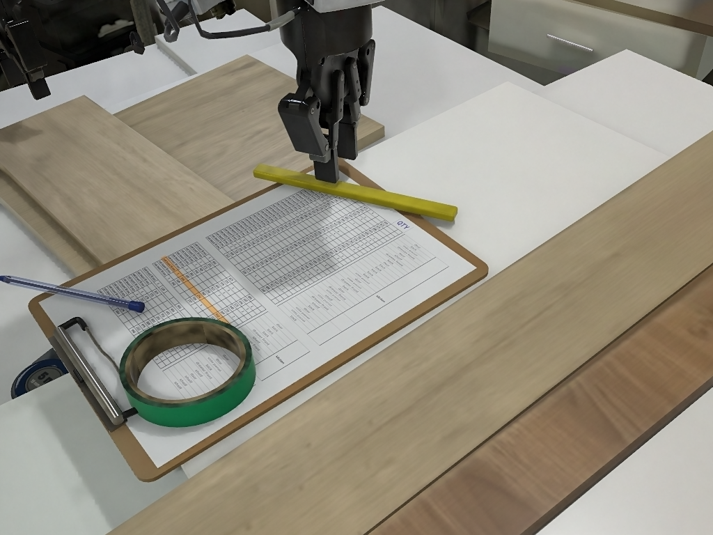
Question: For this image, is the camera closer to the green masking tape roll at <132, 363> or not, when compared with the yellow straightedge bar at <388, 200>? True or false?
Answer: true

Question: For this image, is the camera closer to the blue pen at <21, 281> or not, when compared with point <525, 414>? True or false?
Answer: false

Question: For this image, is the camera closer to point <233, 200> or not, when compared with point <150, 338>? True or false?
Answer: false

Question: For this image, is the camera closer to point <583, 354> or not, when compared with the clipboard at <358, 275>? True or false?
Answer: true

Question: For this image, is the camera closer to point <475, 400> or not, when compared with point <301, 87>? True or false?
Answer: true

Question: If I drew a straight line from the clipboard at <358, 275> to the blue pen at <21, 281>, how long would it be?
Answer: about 283mm

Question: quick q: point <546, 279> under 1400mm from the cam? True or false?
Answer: true

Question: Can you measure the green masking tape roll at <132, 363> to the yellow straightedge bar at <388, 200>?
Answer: about 274mm

